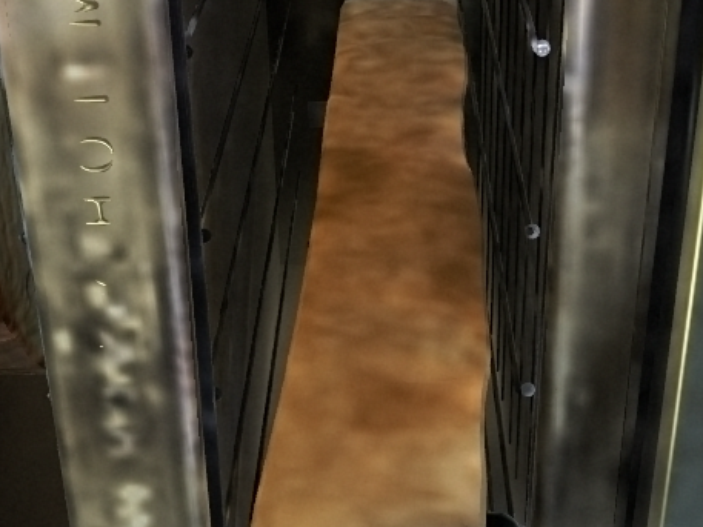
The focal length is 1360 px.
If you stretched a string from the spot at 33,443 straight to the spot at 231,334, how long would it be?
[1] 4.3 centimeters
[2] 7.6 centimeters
2
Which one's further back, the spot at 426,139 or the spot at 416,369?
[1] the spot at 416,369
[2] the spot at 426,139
2
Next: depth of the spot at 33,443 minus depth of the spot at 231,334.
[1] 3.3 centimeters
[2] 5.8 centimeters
2
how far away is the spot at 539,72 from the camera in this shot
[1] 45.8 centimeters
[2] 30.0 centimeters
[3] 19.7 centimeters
3
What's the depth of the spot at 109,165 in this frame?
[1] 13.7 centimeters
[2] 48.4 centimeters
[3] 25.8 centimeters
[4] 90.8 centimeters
1
